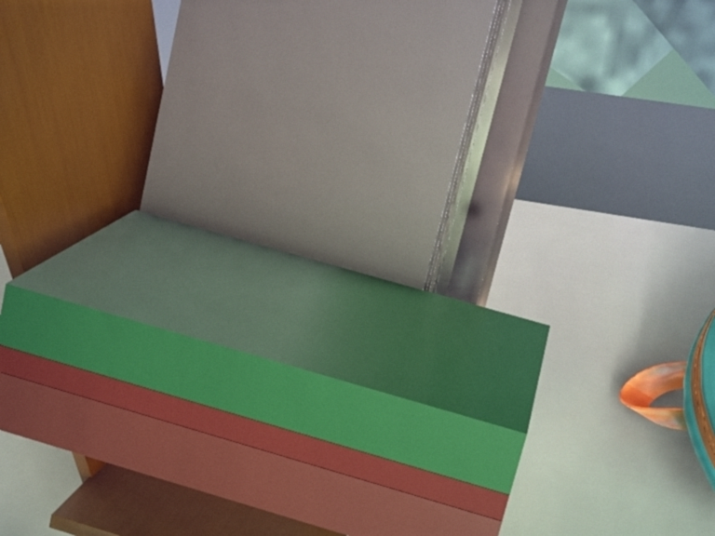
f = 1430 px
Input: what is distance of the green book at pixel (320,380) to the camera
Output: Approximately 60.1cm
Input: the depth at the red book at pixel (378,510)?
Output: Approximately 60.9cm
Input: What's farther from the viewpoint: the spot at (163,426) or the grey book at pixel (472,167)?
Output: The grey book at pixel (472,167)
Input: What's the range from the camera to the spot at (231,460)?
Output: Approximately 61.7cm
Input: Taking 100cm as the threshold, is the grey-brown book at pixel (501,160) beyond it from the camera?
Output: No
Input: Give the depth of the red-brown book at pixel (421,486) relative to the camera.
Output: Approximately 60.3cm
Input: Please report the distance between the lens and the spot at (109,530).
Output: Approximately 83.9cm
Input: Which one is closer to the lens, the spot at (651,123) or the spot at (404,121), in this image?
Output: The spot at (404,121)
